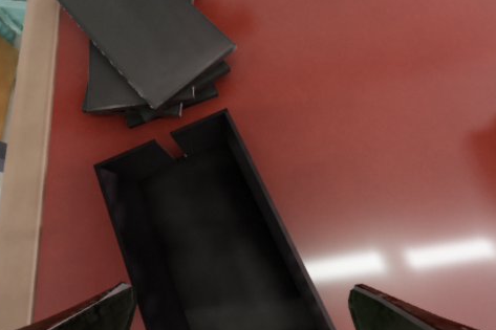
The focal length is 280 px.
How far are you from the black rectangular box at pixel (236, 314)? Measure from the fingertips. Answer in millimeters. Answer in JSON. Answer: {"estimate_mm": 132}
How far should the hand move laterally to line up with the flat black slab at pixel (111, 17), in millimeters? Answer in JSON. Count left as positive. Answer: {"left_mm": 110}
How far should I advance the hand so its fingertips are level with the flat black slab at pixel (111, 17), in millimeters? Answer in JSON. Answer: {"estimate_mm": 187}
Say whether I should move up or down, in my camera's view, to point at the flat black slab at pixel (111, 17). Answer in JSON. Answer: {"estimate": "up"}
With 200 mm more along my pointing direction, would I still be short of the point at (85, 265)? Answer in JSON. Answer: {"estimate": false}
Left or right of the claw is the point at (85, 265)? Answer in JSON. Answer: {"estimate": "left"}
